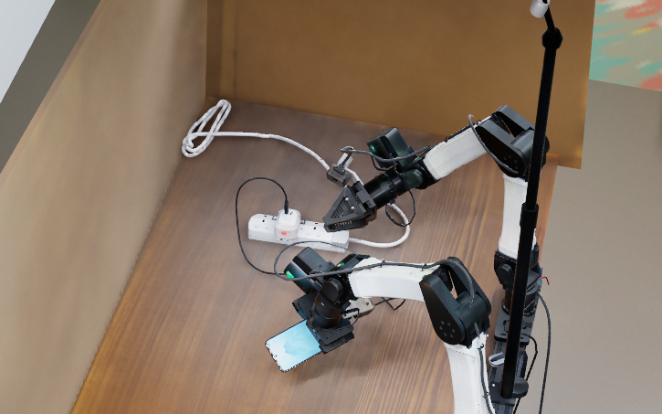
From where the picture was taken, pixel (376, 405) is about 4.18 meters away.
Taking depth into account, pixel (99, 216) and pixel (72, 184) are 0.24 meters apart.
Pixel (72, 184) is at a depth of 3.86 meters.
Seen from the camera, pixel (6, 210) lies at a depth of 3.47 meters.
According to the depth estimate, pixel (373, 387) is 4.21 meters from the camera.
